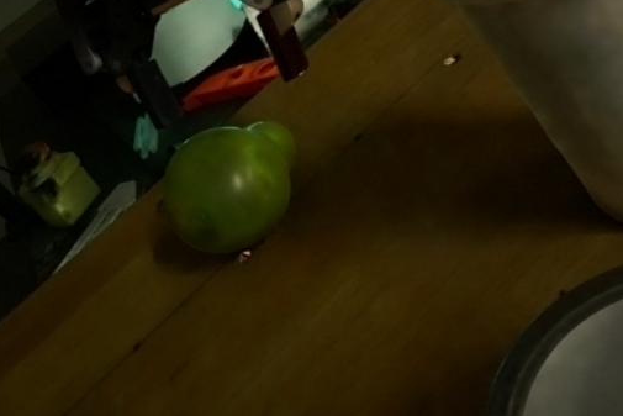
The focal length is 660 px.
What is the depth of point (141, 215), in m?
0.445
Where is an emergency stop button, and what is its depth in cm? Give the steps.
Pixel: (62, 185)
Edges: (22, 150), (84, 212)
Size in pixels = √((84 − 22)² + (212 − 150)²) = 88 px
Physical size ≈ 9.7 cm
Depth = focal length × physical size / size in pixels = 660 × 9.7 / 88 = 72.7 cm
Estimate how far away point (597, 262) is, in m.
0.224
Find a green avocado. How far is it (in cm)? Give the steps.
Pixel: (216, 168)
Edges: (162, 187), (290, 187)
Size in pixels = 290 − 162 = 128 px
Physical size ≈ 6.3 cm
Depth = focal length × physical size / size in pixels = 660 × 6.3 / 128 = 32.5 cm
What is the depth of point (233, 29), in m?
0.782
